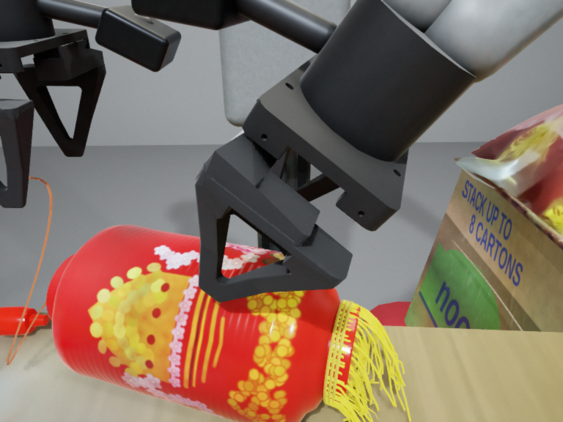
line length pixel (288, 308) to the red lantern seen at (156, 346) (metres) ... 0.078
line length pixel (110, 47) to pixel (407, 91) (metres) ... 0.192
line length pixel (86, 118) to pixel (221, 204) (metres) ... 0.248
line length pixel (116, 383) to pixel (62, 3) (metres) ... 0.239
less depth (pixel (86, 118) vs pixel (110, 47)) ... pixel (110, 47)
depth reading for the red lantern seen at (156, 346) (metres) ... 0.235
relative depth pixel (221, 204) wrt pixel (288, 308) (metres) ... -0.072
